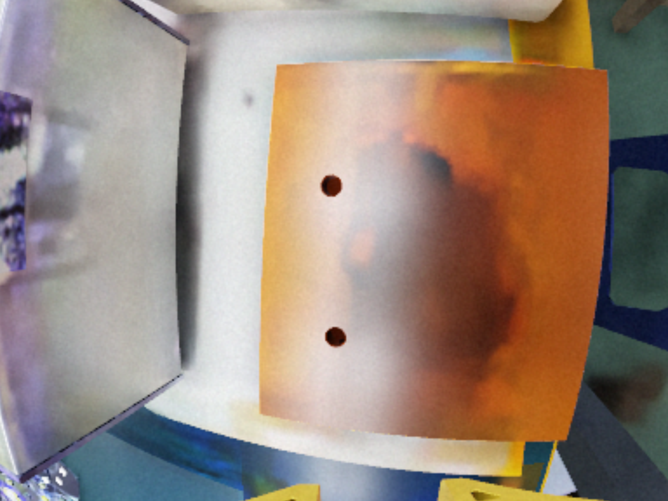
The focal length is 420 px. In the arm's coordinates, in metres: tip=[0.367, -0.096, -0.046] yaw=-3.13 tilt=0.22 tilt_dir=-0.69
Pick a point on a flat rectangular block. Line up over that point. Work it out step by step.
Flat rectangular block: at (472, 171)
Spot straight below the gripper: (395, 405)
Error right in the picture ~ 0.020 m
Error up in the picture ~ 0.072 m
Picture right, in the arm's axes = (cos(yaw), sin(yaw)) = (cos(-3.13), sin(-3.13)) = (-1.000, -0.012)
Picture up, in the arm's axes = (-sin(yaw), cos(yaw)) = (0.012, -1.000)
Move = error right * picture right + error up * picture up = 0.020 * (-1.000, -0.012) + 0.072 * (0.012, -1.000) = (-0.019, -0.072) m
New position = tip + move = (0.367, -0.096) + (-0.019, -0.072) = (0.348, -0.168) m
Length of the move = sqrt((-0.019)**2 + (-0.072)**2) = 0.074 m
Lined up before the move (within 0.02 m)? 0.074 >= 0.02, so no
